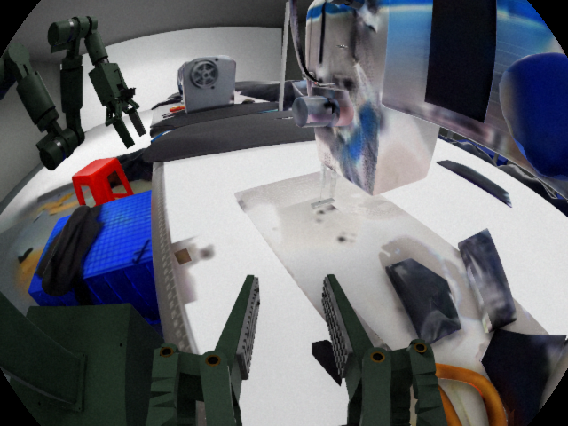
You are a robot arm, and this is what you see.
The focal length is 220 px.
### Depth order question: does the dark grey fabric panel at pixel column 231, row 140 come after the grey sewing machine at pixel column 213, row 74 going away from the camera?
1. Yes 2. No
2. No

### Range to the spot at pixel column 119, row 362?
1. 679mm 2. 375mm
2. 375mm

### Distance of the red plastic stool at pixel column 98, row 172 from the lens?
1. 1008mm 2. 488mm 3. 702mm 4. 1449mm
1. 1008mm

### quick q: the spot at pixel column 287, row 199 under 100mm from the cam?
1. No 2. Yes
1. No

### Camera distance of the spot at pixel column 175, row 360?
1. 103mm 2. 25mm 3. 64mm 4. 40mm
3. 64mm

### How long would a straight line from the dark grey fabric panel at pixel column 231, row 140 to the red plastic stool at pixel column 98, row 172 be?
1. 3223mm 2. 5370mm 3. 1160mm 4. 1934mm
3. 1160mm

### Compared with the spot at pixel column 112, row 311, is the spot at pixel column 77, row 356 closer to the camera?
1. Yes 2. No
1. Yes

